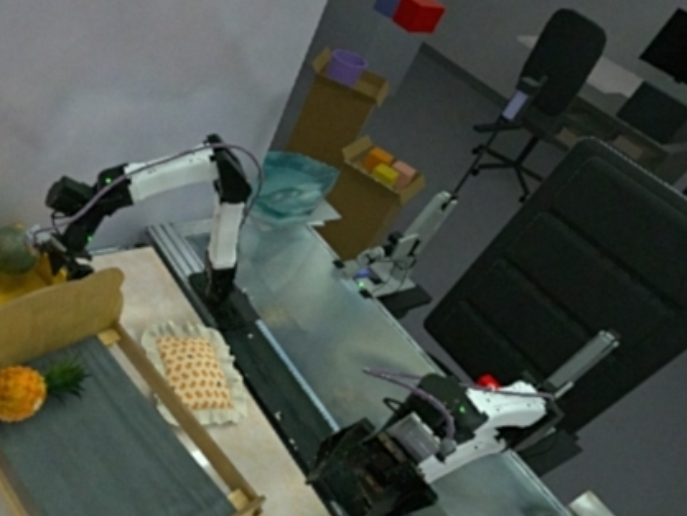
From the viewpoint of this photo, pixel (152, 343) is 127 centimetres away.
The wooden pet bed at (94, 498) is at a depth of 91 centimetres.
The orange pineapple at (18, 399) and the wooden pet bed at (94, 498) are 21 centimetres apart.
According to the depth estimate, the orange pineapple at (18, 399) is 89 centimetres from the camera.
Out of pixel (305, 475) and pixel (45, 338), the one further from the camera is pixel (305, 475).
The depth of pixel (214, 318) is 144 centimetres.
